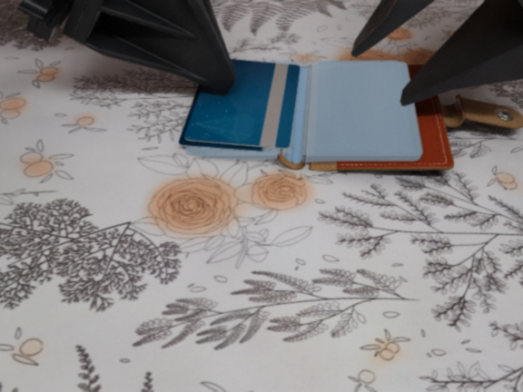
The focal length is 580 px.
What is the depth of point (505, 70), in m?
0.275
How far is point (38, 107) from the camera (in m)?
0.313
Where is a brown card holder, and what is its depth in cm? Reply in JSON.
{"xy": [340, 114], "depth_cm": 31.9}
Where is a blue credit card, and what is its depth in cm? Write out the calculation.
Position in the image: (250, 119)
Opposite edges: (197, 98), (294, 107)
Span in the image = √((294 - 197)² + (107 - 98)²) = 97 px
Physical span ≈ 5.4 cm
Depth = focal length · physical span / span in the image = 580 · 5.4 / 97 = 32.3 cm
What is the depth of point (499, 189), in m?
0.300
